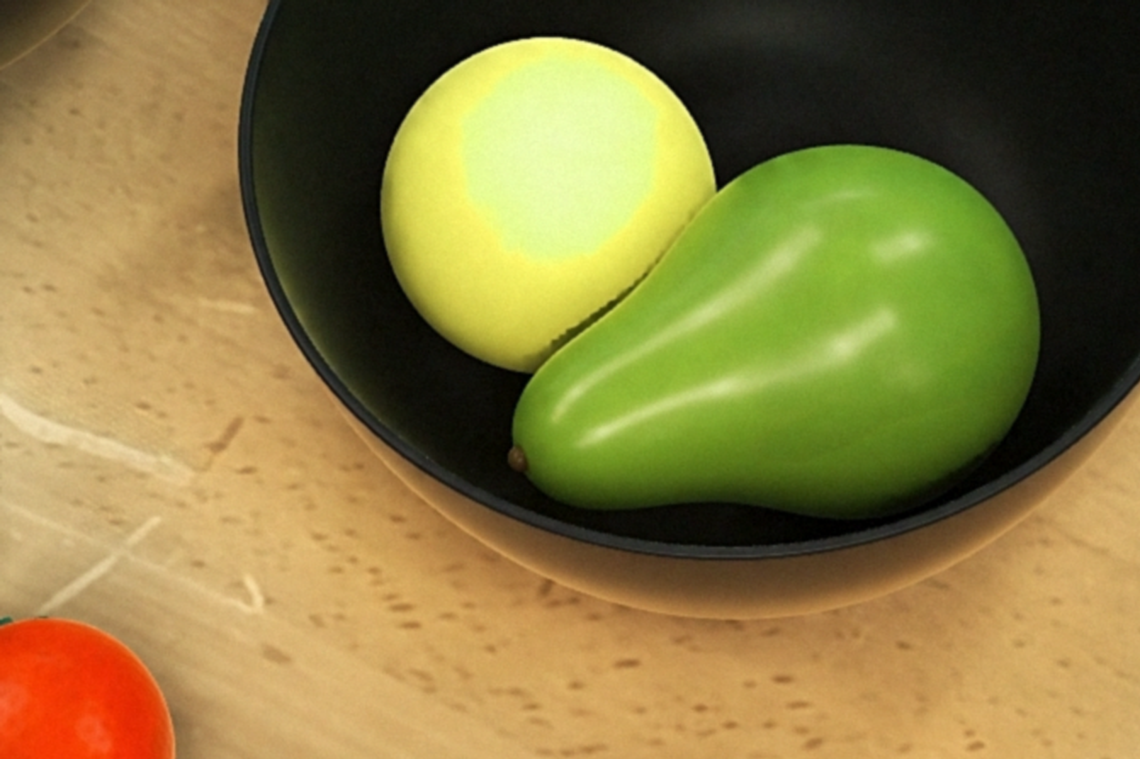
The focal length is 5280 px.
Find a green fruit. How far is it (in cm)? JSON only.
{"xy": [841, 350], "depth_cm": 88.8}
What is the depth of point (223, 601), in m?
0.94
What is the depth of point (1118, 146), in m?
0.95
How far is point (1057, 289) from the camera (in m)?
0.95
